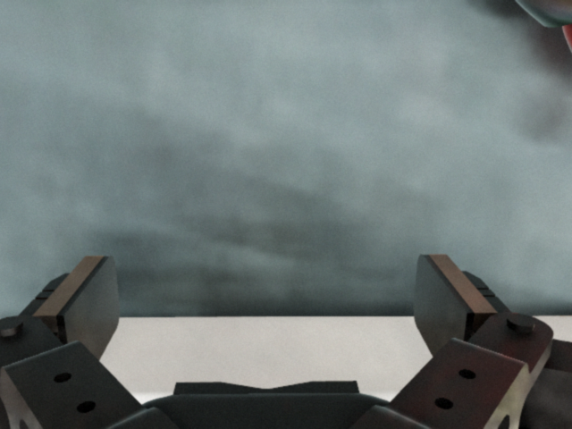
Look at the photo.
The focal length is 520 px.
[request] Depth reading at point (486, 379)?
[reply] 3.1 inches
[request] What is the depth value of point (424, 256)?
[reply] 5.6 inches
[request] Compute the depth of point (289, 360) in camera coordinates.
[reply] 5.8 inches
